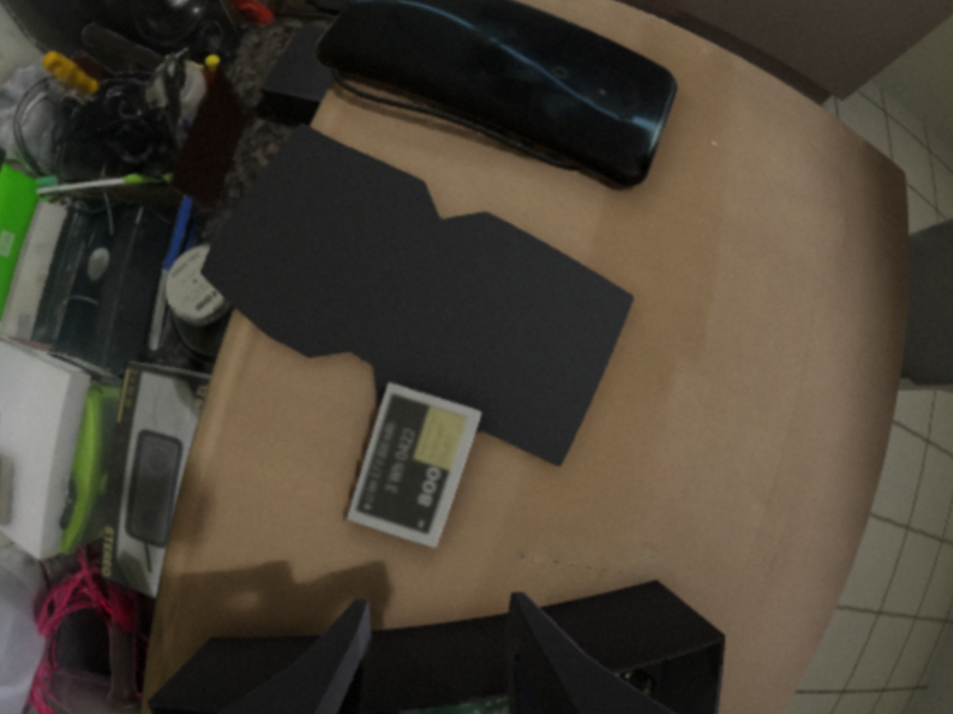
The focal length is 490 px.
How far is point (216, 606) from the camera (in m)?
0.175
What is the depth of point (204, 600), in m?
0.176
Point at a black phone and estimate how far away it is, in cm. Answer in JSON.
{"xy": [602, 103], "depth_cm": 16.2}
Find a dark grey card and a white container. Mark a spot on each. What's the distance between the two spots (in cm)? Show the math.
Dark grey card: pixel (436, 322), depth: about 17.1 cm
White container: pixel (5, 593), depth: about 35.1 cm
Difference across the image: about 48.3 cm
Depth difference = 35.1 - 17.1 = 18.0 cm
Total distance = sqrt(difference across the image^2 + depth difference^2) = sqrt(48.3^2 + 18.0^2) = 51.5 cm
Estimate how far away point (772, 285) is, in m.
0.166
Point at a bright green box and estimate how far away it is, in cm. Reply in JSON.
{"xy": [11, 184], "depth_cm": 31.2}
